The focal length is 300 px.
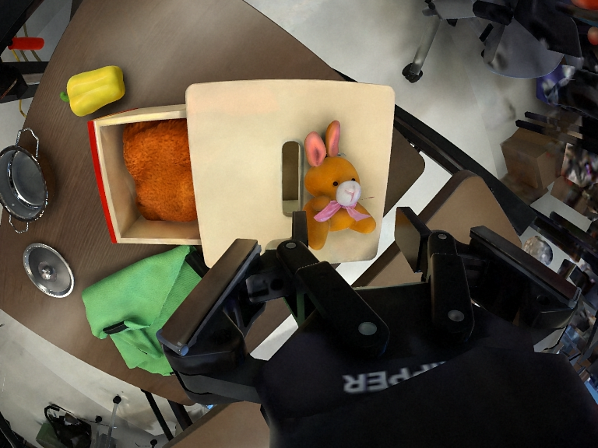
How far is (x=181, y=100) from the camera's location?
27.9cm

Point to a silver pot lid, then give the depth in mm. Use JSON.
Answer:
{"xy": [55, 270], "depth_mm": 335}

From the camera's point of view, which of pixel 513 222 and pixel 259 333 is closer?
pixel 513 222

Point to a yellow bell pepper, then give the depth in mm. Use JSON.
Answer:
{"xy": [86, 86], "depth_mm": 217}

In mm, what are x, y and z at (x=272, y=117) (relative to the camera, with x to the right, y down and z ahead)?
(-18, -73, 198)

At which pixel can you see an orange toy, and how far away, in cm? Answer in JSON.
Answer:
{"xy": [334, 194], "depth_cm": 19.6}

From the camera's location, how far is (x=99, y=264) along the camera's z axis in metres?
0.35

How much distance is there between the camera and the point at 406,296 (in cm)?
9.1

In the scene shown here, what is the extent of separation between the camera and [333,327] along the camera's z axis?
0.08m

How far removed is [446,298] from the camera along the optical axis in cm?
7.9

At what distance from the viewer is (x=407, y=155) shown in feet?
1.13

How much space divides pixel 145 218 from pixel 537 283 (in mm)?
308

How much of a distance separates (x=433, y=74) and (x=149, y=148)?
3.582ft

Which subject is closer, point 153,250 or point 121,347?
point 153,250

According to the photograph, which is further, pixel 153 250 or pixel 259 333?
pixel 259 333

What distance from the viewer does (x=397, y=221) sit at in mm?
163

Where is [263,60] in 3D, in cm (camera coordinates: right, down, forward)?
(-3.6, -16.7, 27.4)

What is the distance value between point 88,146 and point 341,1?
0.93 m

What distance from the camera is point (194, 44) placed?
25.5 cm

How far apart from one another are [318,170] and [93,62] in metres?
0.28
